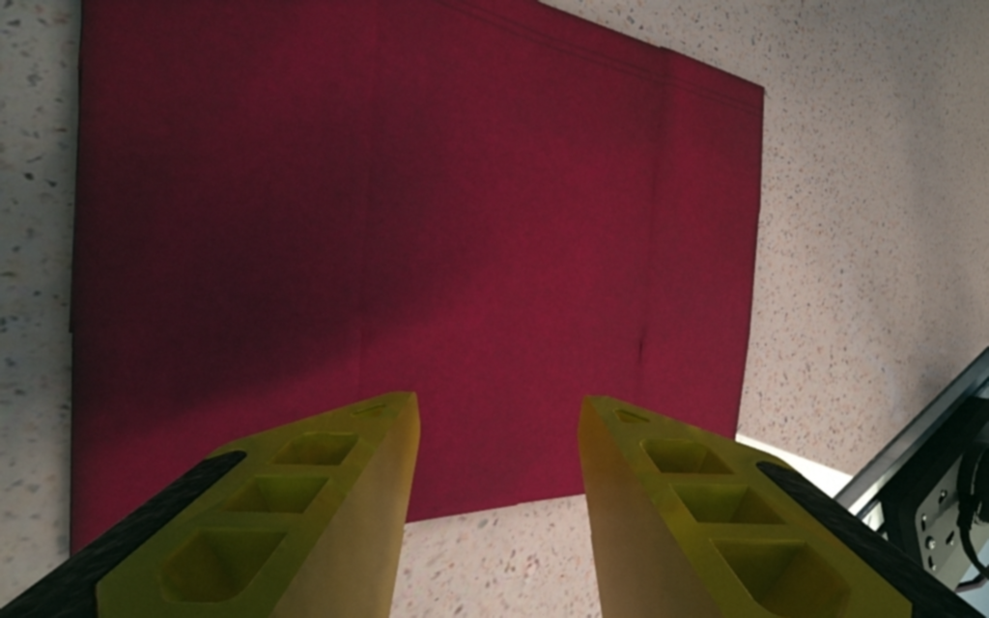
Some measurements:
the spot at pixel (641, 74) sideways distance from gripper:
Right 6.9 centimetres.
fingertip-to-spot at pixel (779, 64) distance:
31.2 centimetres.
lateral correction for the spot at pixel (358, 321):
Left.
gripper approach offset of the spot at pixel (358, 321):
5.9 centimetres.
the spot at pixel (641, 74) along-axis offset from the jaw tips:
17.3 centimetres.
